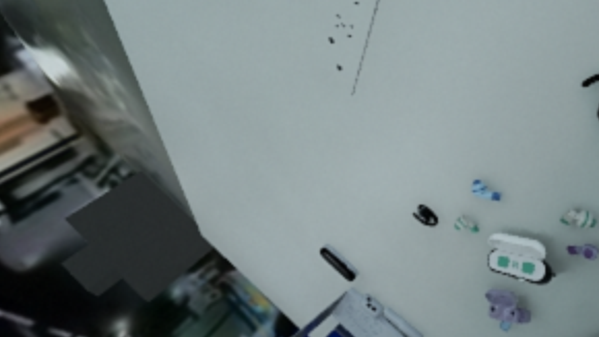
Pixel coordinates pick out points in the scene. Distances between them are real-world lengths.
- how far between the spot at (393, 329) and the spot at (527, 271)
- about 592 millimetres
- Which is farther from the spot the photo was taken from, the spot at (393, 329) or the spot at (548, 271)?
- the spot at (393, 329)
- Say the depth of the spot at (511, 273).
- about 380 millimetres
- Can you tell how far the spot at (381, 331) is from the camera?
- about 936 millimetres
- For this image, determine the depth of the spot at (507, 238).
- about 381 millimetres
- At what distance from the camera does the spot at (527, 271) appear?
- about 365 millimetres
